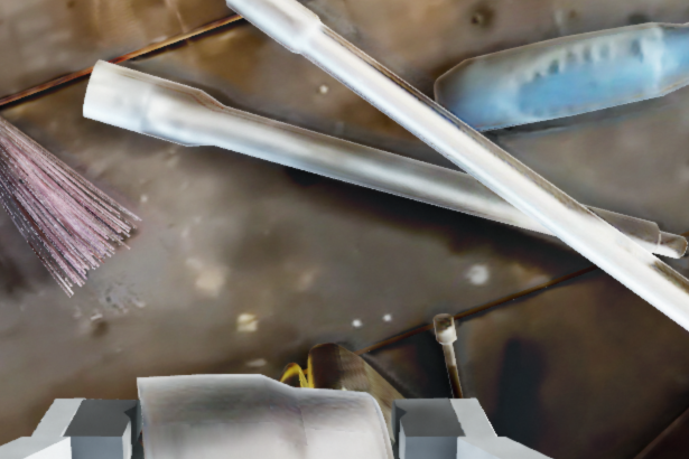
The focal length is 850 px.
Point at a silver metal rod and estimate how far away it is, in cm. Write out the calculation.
Location: (254, 6)
Edges: (470, 174), (492, 142)
Apparent size = sqrt((492 - 470)^2 + (174 - 142)^2) = 39 px
True size ≈ 1.5 cm
Depth = focal length * true size / apparent size = 850 * 1.5 / 39 = 32.7 cm
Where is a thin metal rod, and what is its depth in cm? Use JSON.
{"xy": [443, 330], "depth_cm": 37.1}
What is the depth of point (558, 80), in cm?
33.9
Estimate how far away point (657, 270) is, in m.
0.30
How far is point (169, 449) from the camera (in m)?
0.14
